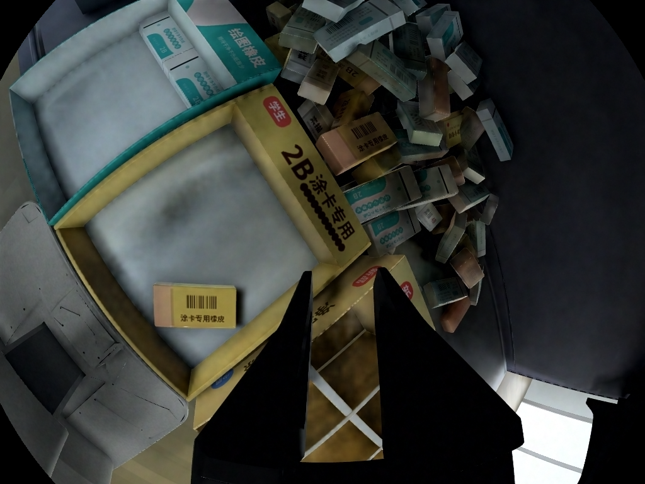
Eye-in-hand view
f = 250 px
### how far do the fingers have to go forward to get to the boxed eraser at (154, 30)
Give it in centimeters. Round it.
12

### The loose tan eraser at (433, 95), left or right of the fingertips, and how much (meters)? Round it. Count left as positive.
-0.07

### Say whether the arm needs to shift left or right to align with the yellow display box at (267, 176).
left

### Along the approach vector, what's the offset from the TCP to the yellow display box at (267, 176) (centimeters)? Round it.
8

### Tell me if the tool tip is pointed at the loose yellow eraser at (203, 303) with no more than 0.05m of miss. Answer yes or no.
no

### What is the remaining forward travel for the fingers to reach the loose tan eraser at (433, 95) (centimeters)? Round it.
12

